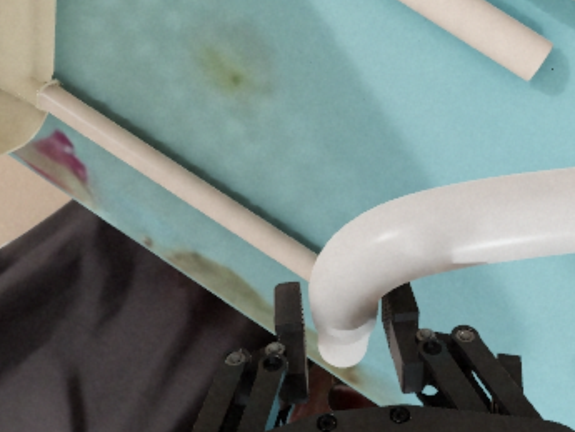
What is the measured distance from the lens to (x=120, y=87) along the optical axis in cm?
39.1

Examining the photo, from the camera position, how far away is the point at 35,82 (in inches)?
15.67

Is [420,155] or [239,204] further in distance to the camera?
[239,204]

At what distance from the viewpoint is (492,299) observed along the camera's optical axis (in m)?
0.33

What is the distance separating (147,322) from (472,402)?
0.69m

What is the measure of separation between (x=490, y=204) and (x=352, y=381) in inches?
13.42

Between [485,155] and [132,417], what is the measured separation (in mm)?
537

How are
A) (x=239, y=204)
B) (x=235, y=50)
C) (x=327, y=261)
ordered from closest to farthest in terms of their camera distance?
(x=327, y=261) < (x=235, y=50) < (x=239, y=204)

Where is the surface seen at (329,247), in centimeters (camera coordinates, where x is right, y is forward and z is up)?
(1.1, 13.7, -0.8)

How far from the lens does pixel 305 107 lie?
1.070 ft

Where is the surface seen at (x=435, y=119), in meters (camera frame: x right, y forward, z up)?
(0.081, 0.289, 0.052)

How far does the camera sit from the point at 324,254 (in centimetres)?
13.9

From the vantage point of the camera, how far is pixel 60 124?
440 millimetres

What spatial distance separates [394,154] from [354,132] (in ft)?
0.09

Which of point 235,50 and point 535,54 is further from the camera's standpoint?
point 235,50

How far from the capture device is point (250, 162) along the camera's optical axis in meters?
0.37

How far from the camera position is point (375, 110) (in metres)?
0.30

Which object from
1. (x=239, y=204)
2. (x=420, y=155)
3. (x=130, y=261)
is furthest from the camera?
(x=130, y=261)

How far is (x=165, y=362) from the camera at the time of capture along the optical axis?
0.69 metres

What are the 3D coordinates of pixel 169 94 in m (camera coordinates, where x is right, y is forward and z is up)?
(-0.075, 0.373, 0.078)

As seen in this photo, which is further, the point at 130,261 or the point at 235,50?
the point at 130,261

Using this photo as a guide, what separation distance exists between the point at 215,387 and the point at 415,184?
0.699 feet

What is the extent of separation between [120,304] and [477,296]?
58.4 centimetres
